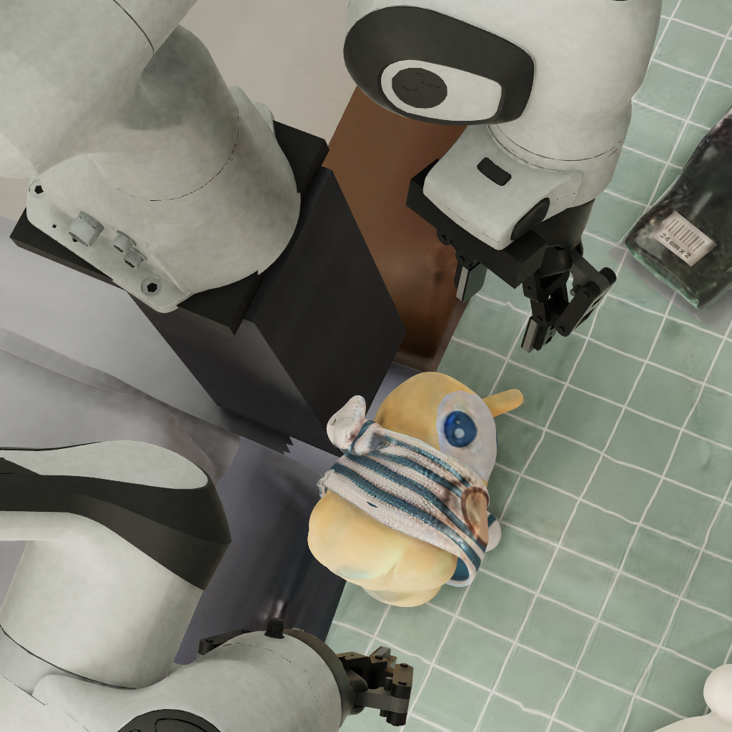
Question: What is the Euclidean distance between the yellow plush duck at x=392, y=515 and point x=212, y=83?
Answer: Measured point to point, the yellow plush duck at x=392, y=515 and point x=212, y=83 are 1.1 feet apart.

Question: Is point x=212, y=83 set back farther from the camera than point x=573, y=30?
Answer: yes

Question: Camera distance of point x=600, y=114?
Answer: Measured from the camera, point x=600, y=114 is 3.9 feet away.

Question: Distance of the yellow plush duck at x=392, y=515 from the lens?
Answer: In this image, the depth of the yellow plush duck at x=392, y=515 is roughly 4.6 feet.

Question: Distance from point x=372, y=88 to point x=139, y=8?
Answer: The 3D distance between point x=139, y=8 and point x=372, y=88 comes to 0.6 feet.

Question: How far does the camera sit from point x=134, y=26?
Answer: Seen from the camera, point x=134, y=26 lies at a depth of 4.1 feet.

